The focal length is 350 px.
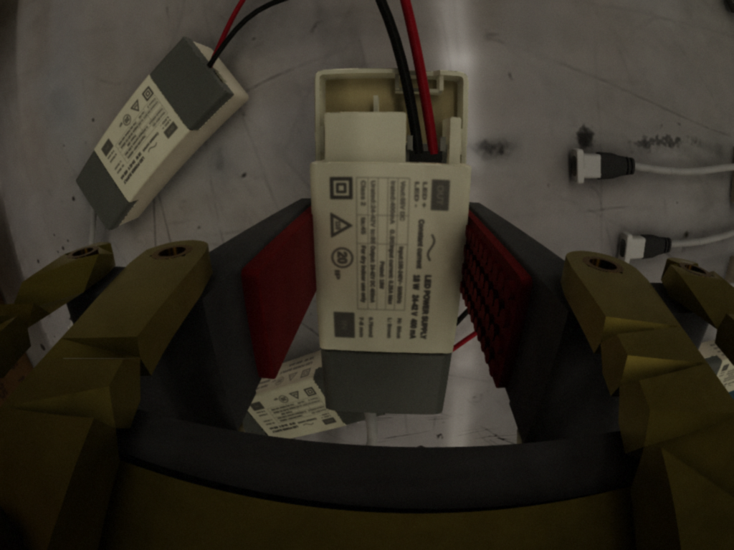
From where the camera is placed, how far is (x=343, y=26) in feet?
0.458

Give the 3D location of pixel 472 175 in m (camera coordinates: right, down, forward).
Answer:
(0.052, -0.049, 0.163)

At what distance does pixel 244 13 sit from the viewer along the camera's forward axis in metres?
0.138

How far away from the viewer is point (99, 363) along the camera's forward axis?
0.020 metres

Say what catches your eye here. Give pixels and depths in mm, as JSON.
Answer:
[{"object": "white module", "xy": [358, 173], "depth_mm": 83}]

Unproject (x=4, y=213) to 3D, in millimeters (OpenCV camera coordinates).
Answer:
(-319, -55, 191)

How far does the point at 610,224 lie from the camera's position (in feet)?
0.540

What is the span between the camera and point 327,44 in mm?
144

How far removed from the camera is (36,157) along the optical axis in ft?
0.563

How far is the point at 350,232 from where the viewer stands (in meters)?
0.088

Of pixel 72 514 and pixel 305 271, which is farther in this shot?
pixel 305 271

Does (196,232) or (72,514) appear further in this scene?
(196,232)

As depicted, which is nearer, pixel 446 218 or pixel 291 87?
pixel 446 218

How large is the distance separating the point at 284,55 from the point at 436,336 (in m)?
0.147

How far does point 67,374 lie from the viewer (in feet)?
0.060

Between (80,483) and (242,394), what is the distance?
0.137ft

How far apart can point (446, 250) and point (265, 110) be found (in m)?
0.124

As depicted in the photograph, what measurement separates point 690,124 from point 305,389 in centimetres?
27.8
